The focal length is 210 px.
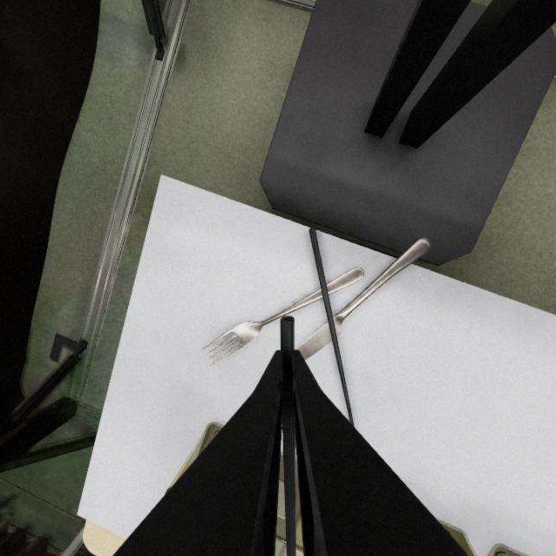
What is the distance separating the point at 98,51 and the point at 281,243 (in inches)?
51.55

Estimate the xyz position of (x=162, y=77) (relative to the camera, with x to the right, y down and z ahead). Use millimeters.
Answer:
(-444, -794, 803)

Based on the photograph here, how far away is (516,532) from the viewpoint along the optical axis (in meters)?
0.243

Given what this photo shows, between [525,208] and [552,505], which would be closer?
[552,505]

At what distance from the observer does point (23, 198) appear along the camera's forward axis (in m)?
0.899

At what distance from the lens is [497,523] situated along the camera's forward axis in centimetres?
24.5

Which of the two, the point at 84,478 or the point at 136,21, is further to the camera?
the point at 84,478

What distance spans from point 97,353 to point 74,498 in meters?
0.842

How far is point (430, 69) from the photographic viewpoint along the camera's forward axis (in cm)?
46.4

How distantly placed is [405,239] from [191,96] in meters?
0.966

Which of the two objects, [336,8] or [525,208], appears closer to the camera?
[336,8]

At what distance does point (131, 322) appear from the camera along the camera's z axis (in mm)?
286

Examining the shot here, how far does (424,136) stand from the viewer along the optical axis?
44.6cm

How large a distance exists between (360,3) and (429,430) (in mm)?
889

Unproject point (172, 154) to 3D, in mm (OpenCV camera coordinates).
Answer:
(-429, -523, 870)

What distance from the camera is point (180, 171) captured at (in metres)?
0.876

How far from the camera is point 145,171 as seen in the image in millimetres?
902

